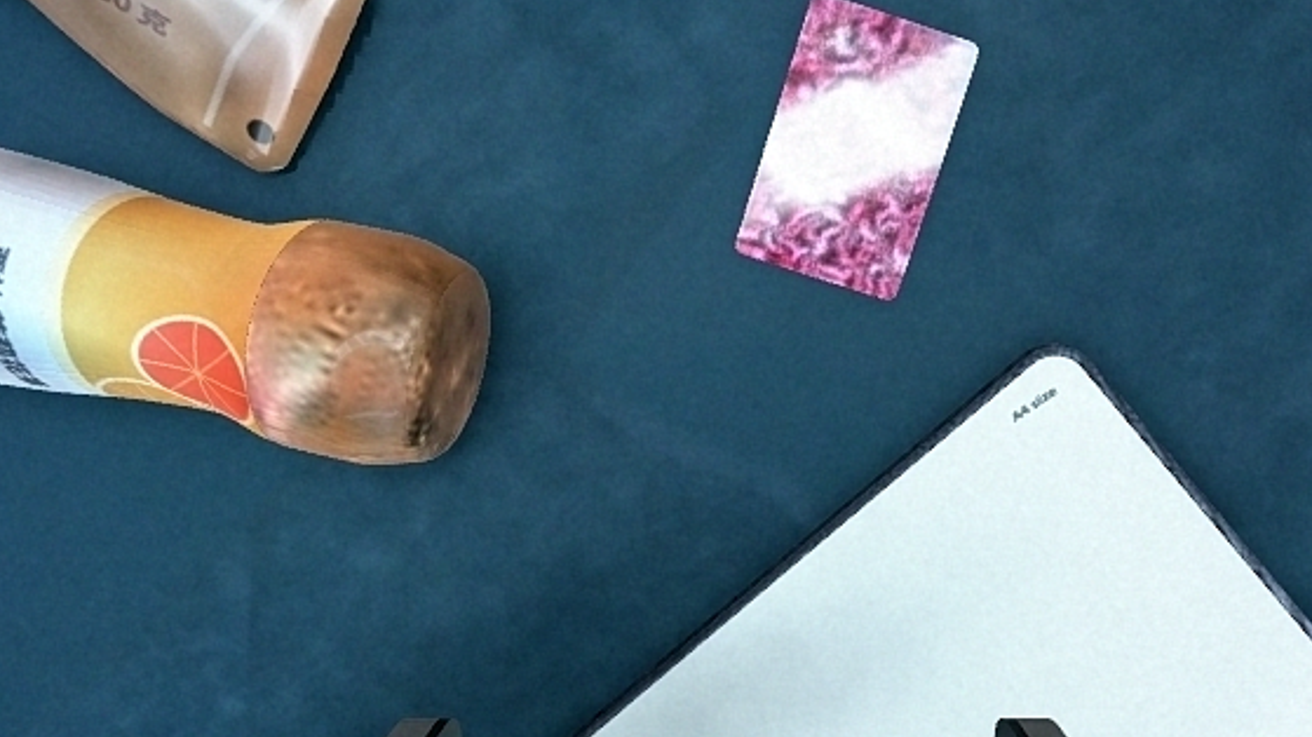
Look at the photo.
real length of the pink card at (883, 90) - 9 centimetres
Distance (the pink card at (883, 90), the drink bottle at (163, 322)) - 21 centimetres
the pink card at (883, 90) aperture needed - 6 centimetres
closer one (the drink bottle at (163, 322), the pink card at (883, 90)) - The drink bottle
